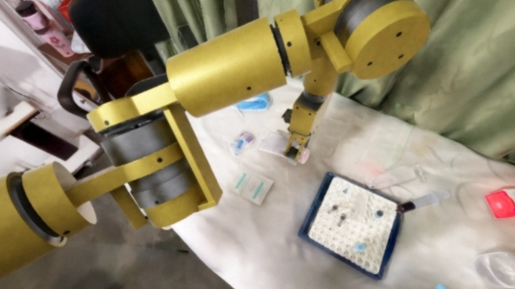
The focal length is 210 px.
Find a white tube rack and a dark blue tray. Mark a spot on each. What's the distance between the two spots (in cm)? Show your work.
White tube rack: at (331, 240), depth ≈ 47.4 cm
Dark blue tray: at (387, 256), depth ≈ 45.4 cm
Offset across the image ≈ 11.5 cm
Depth offset = 47.4 - 45.4 = 2.0 cm
Straight-line distance = sqrt(offset across the image^2 + depth offset^2) = sqrt(11.5^2 + 2.0^2) = 11.7 cm
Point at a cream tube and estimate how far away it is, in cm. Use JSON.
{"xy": [279, 140], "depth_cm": 58.0}
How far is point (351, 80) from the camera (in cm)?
68.9
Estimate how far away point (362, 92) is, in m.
0.684
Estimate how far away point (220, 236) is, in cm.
52.1
